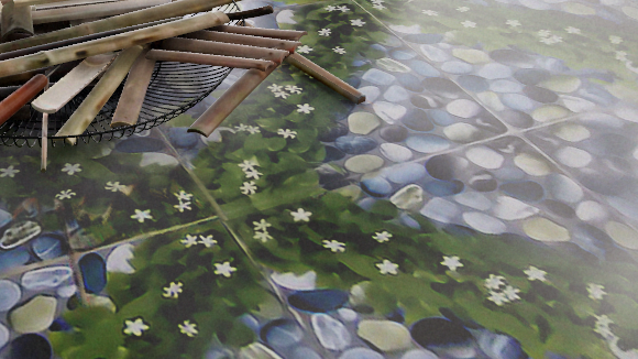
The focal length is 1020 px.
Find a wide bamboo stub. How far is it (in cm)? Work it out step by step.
Position in the image: (11, 25)
Edge pixels: (1, 20), (31, 17)
Span in the image = √((31 - 1)² + (20 - 17)²) = 30 px
True span ≈ 3.8 cm
Distance = focal length · true span / span in the image = 1020 · 3.8 / 30 = 129.2 cm
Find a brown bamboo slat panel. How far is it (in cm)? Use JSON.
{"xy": [268, 53], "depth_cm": 120.9}
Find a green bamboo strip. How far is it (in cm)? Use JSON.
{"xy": [205, 20], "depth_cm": 128.7}
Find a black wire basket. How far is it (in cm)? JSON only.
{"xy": [216, 85], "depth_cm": 117.4}
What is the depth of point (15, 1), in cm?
126.4
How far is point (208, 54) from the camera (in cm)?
123.9
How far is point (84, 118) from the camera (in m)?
1.155
